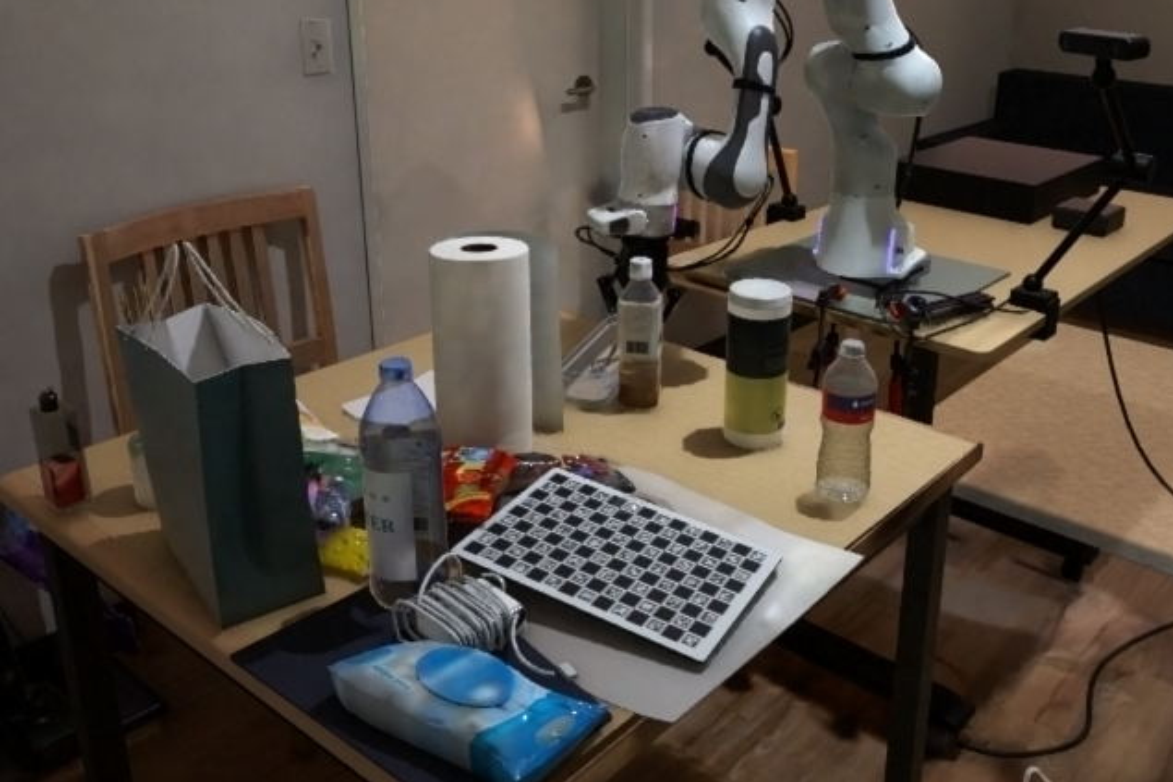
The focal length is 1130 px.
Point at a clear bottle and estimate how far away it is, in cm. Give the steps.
Position in the image: (634, 333)
Endpoints: (640, 279), (640, 408)
Size in the image = 408 - 279 = 129 px
Physical size ≈ 18.9 cm
Distance = focal length * physical size / size in the image = 1130 * 18.9 / 129 = 165.6 cm
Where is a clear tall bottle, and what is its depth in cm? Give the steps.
Position in the image: (418, 514)
Endpoints: (364, 494), (445, 488)
Size in the image = sqrt((445 - 364)^2 + (494 - 488)^2) = 81 px
Physical size ≈ 7.7 cm
Distance = focal length * physical size / size in the image = 1130 * 7.7 / 81 = 107.4 cm
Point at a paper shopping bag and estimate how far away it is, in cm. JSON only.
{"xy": [222, 394], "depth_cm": 105.5}
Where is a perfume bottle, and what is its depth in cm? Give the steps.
Position in the image: (60, 429)
Endpoints: (48, 386), (71, 510)
Size in the image = sqrt((71 - 48)^2 + (510 - 386)^2) = 126 px
Physical size ≈ 15.2 cm
Distance = focal length * physical size / size in the image = 1130 * 15.2 / 126 = 136.3 cm
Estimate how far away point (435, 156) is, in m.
2.808
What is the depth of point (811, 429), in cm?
158.0
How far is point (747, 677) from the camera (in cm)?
225.0
